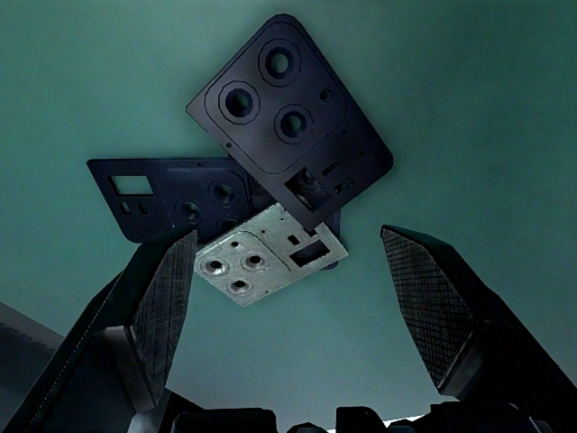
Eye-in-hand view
Is the spot at pixel (40, 0) on the gripper's right or left side?
(1) left
(2) right
-> 1
Is the gripper currently to the right of the spot at pixel (215, 208), so that it must move left?
(1) No
(2) Yes
-> 2
The gripper needs to line up with the silver-grey metal plate at (271, 232); what side-to-side move does that take (m)? Round it.
-> left 0.01 m
How far are the fingers' ends from the dark plate at (270, 102)?
(1) 0.04 m
(2) 0.02 m
-> 1
lateral delta fingertips to the spot at pixel (235, 389)
(1) right 0.05 m
(2) left 0.05 m
-> 2
